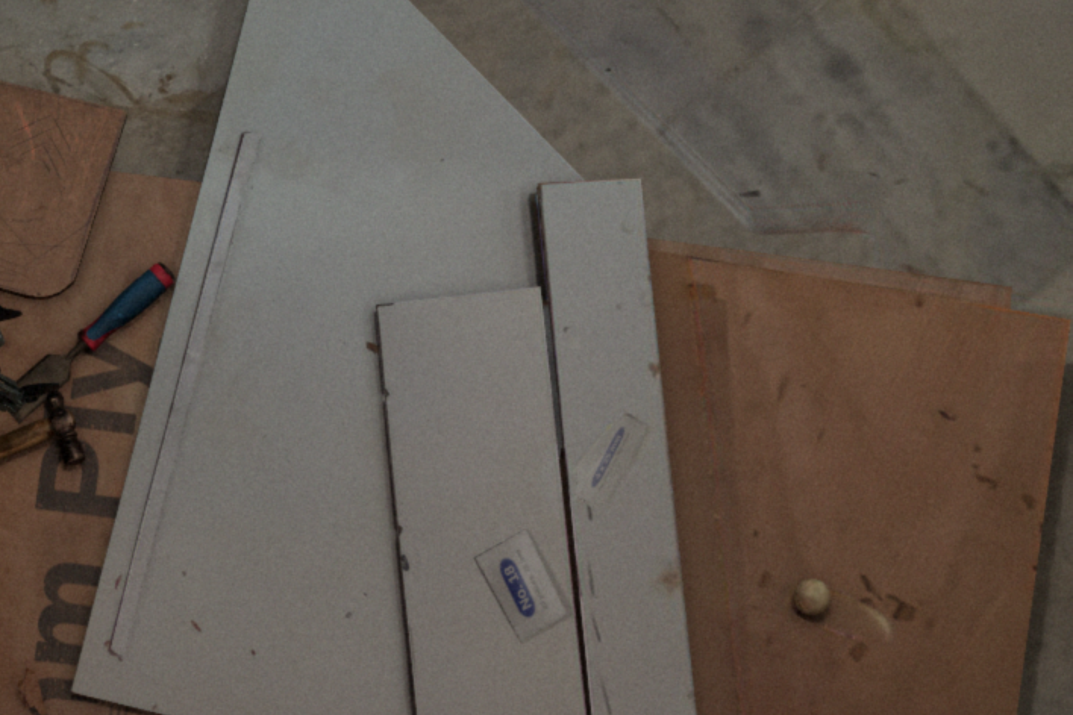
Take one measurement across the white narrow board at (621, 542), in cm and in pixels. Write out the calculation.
Real size ~ 12.6 cm
Edges: (573, 548), (678, 537)
Apparent size = sqrt((678 - 573)**2 + (548 - 537)**2) = 106 px
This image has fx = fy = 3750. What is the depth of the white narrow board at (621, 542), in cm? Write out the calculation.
Distance from the camera = focal length * real size / apparent size = 3750 * 12.6 / 106 = 445.8 cm
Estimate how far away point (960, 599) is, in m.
4.466
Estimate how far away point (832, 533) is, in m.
4.472
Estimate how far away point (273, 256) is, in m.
4.526
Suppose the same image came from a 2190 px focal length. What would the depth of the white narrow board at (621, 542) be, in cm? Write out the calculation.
Distance from the camera = focal length * real size / apparent size = 2190 * 12.6 / 106 = 260.3 cm
